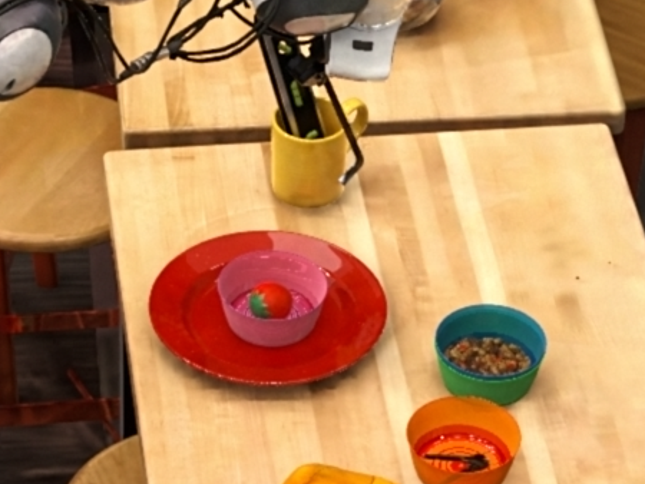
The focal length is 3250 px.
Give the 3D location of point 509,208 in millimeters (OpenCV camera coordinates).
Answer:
(213, -38, 3714)

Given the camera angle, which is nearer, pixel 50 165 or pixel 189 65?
pixel 189 65

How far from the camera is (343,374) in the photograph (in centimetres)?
348.0

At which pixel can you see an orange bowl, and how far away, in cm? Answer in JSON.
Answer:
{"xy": [463, 437], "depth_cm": 340.2}

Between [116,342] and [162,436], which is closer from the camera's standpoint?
[162,436]

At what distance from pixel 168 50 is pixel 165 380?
46.8cm

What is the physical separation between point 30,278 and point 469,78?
4.365ft

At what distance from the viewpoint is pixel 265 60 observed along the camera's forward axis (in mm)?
3647

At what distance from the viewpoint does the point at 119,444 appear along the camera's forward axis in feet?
12.60

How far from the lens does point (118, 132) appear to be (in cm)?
430.4

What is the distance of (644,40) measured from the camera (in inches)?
178.18

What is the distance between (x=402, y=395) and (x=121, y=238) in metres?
0.40

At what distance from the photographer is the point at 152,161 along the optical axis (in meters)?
3.76

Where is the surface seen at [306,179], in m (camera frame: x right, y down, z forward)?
(-0.019, -0.070, 3.669)

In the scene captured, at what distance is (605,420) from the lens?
3.44 meters

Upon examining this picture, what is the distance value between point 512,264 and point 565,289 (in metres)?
0.07

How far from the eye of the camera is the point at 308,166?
11.997 ft
